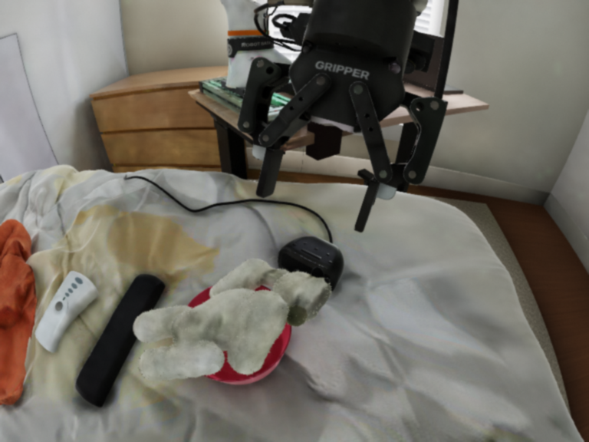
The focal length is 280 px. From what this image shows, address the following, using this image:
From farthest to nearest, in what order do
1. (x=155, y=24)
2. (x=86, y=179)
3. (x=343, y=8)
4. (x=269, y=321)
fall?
(x=155, y=24)
(x=86, y=179)
(x=269, y=321)
(x=343, y=8)

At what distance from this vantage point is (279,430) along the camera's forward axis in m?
0.22

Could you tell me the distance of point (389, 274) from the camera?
1.336 feet

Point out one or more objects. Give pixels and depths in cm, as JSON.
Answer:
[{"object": "white teddy bear", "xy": [246, 323], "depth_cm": 20.8}, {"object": "black bar", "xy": [100, 369], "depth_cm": 26.5}, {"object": "dresser drawer", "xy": [166, 142], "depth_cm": 141.2}, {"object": "white remote", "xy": [70, 304], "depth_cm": 30.4}]

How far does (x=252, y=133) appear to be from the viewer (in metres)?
0.20

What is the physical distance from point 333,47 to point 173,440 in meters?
0.39

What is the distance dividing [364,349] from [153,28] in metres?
2.08

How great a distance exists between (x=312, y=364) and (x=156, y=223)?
0.35 m

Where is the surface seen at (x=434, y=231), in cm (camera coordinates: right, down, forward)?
(25.8, 1.9, 47.5)

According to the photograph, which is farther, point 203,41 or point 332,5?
point 203,41

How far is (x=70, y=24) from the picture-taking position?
37.33 inches

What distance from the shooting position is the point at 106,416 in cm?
23.1

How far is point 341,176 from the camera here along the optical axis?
195.4 cm

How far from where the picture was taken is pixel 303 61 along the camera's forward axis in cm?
17.6

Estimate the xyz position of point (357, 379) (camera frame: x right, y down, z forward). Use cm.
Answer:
(6.9, 17.6, 27.4)

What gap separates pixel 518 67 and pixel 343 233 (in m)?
1.81

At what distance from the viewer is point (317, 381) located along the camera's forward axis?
0.28m

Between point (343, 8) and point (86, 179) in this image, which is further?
point (86, 179)
